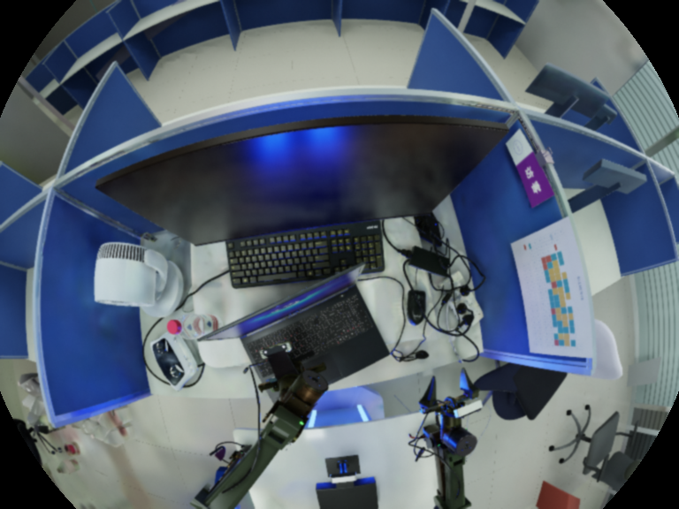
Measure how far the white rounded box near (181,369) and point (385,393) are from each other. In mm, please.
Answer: 1185
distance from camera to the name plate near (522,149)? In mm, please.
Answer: 445
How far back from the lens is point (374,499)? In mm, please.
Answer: 558
